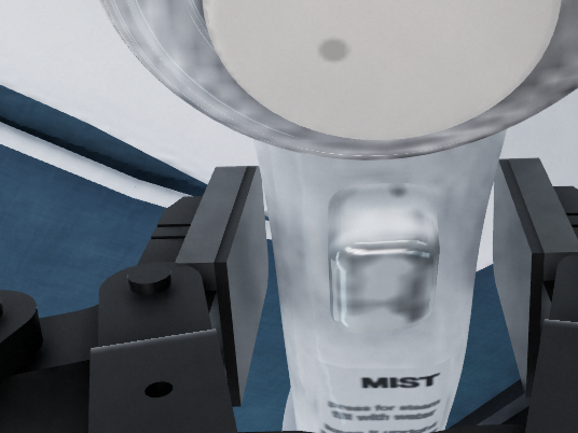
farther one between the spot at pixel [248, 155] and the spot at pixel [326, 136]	The spot at pixel [248, 155]
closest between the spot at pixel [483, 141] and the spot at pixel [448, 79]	The spot at pixel [448, 79]
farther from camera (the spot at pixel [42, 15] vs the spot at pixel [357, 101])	The spot at pixel [42, 15]
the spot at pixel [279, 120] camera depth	9.7 cm
